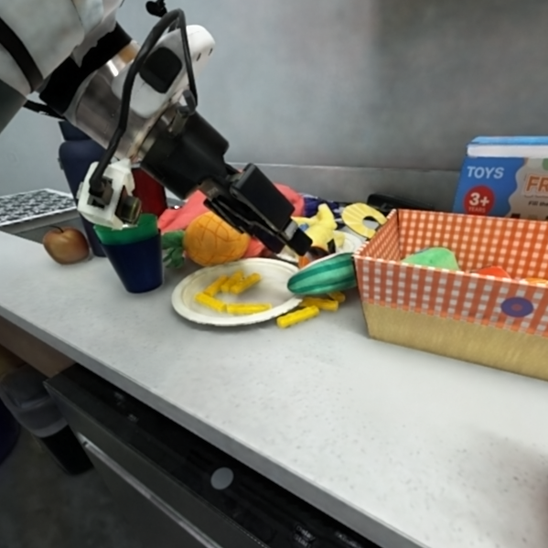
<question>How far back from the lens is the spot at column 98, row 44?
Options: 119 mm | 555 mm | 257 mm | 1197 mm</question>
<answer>257 mm</answer>
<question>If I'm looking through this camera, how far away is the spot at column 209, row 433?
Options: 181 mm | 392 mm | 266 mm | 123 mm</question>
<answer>266 mm</answer>
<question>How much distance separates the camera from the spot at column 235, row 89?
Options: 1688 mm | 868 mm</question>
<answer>868 mm</answer>
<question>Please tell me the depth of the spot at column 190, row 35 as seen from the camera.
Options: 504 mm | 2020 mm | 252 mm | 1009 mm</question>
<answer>252 mm</answer>
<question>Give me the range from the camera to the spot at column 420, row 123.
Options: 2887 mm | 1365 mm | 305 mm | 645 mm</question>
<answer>645 mm</answer>
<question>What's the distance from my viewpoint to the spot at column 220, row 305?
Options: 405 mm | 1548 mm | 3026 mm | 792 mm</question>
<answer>405 mm</answer>
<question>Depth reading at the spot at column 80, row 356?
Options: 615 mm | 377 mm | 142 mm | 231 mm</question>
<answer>377 mm</answer>
